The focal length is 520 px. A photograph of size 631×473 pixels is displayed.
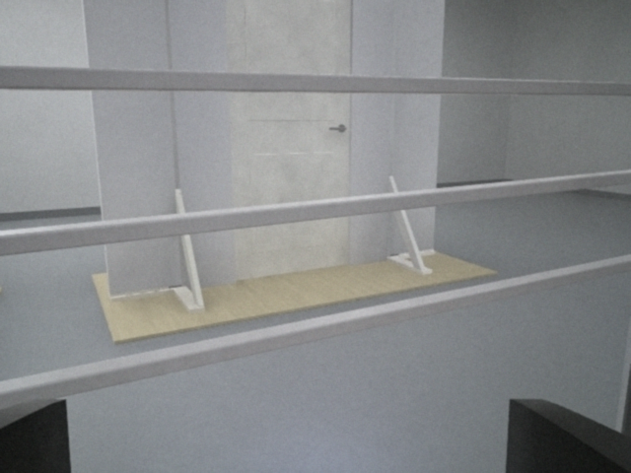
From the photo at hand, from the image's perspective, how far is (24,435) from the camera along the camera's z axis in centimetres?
8.7

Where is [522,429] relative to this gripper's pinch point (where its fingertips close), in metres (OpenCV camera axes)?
(0.043, -0.006, -0.008)

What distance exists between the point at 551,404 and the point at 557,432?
13 millimetres

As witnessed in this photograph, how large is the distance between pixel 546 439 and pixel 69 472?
89 mm

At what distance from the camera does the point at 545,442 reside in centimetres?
8.6

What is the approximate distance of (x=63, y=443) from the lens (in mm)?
100

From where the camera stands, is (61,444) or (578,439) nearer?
(578,439)

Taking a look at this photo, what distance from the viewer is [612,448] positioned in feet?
0.241

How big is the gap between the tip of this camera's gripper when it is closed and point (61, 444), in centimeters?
4.3

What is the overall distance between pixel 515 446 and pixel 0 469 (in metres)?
0.088

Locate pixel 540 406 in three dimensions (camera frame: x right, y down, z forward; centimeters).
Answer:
(4.0, 3.0, 9.3)

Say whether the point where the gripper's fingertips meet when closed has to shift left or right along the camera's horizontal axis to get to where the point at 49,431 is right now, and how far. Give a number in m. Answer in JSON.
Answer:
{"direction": "left", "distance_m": 0.043}

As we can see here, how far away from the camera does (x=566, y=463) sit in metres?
0.080

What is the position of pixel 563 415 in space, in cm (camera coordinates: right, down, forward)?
(4.2, 3.0, 8.8)

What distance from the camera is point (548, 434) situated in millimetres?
85

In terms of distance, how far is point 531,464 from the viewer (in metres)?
0.091

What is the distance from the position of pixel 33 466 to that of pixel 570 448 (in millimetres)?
88

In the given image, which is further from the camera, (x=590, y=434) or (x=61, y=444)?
(x=61, y=444)

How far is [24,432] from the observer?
0.286 feet

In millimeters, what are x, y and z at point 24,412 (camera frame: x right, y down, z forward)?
(-50, 30, 89)

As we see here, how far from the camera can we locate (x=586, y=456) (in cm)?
7.5
